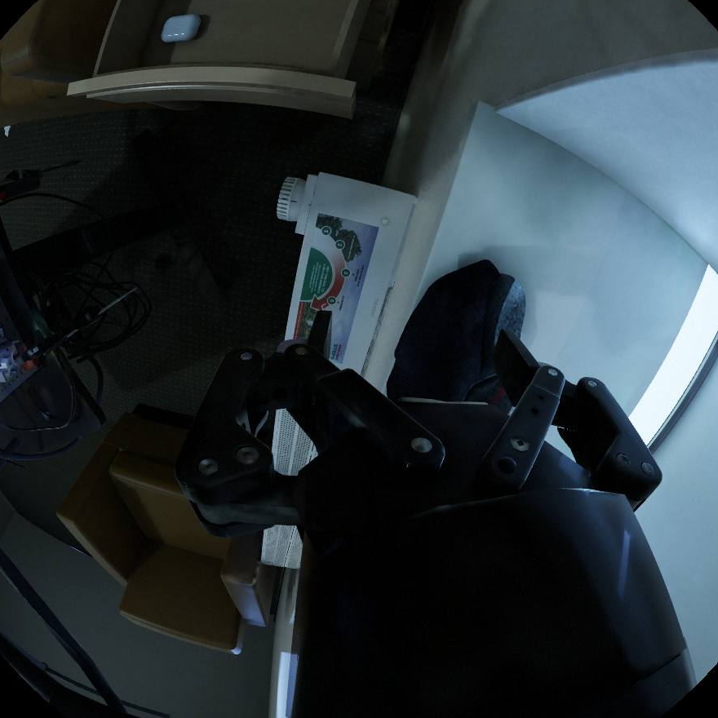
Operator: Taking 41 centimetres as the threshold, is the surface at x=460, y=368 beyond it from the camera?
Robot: no
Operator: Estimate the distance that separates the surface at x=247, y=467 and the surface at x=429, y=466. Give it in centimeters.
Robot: 4.1 centimetres
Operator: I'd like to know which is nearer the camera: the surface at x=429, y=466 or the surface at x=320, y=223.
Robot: the surface at x=429, y=466
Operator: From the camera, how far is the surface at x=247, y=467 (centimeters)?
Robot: 6.8 centimetres
